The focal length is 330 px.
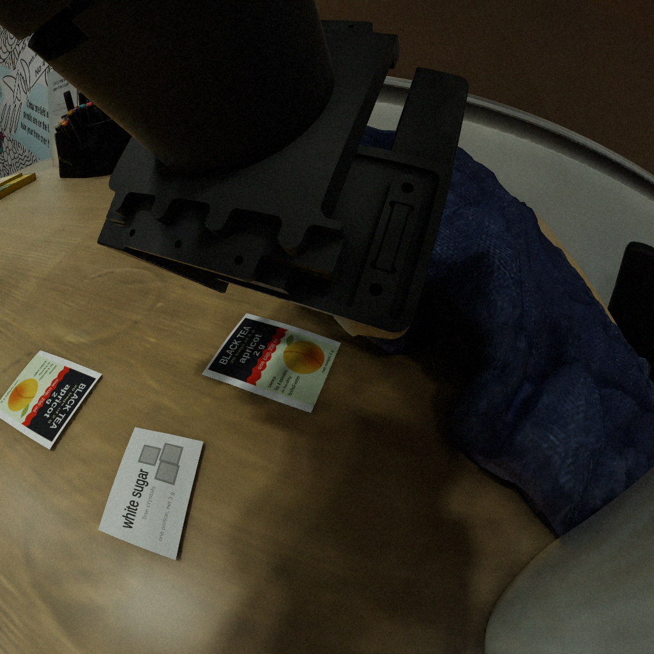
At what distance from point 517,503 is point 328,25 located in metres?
0.22

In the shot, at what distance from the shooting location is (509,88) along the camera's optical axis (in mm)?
443

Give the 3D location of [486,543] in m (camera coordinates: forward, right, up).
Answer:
(0.113, 0.071, -0.096)

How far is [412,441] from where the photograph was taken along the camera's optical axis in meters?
0.15

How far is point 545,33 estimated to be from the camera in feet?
1.12

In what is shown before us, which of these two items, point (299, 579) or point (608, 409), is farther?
point (608, 409)

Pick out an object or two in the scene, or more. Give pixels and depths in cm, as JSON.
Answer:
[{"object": "tea packet", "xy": [276, 366], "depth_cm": 18.2}, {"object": "sugar packet", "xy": [148, 522], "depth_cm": 10.6}]

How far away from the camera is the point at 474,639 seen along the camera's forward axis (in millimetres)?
79

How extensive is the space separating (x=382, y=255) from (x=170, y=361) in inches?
5.84

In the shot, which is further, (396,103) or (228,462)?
(396,103)

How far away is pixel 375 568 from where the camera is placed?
106mm

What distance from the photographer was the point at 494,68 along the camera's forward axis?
0.43 m

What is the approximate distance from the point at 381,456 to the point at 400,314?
0.305ft

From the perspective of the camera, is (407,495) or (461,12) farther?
(461,12)

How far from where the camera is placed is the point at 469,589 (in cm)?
9.7

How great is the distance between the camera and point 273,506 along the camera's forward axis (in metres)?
0.12

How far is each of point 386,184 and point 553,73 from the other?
0.68m

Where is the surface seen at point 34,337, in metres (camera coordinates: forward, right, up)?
(0.175, -0.213, -0.008)
